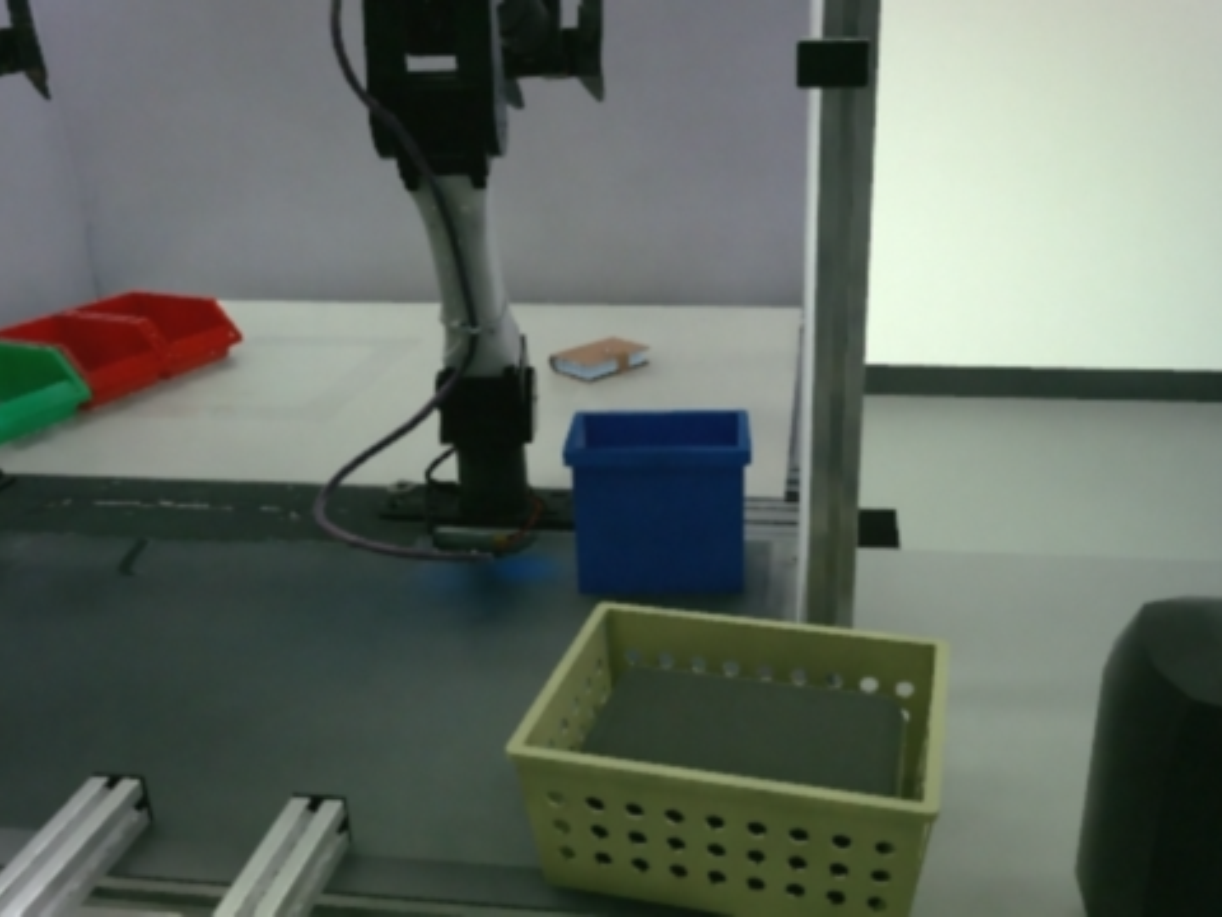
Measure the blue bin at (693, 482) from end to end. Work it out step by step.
Actual size ≈ 14.6 cm
Edge pixels: (656, 410), (656, 593)
Size in the image = 593 - 410 = 183 px
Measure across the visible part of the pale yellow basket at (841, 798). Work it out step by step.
Actual size ≈ 20.7 cm
Edge pixels: (509, 741), (939, 788)
Size in the image = sqrt((939 - 509)^2 + (788 - 741)^2) = 433 px
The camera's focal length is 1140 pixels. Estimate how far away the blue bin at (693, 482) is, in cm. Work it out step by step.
Depth = focal length * actual size / size in the image = 1140 * 14.6 / 183 = 91.0 cm
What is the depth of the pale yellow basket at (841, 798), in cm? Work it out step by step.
Depth = focal length * actual size / size in the image = 1140 * 20.7 / 433 = 54.5 cm
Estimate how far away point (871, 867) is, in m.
0.538
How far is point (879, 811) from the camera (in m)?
0.515
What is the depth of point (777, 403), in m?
1.307
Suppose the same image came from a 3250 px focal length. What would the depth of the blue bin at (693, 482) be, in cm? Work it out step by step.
Depth = focal length * actual size / size in the image = 3250 * 14.6 / 183 = 259.3 cm
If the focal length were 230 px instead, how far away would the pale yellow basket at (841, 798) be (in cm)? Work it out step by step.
Depth = focal length * actual size / size in the image = 230 * 20.7 / 433 = 11.0 cm
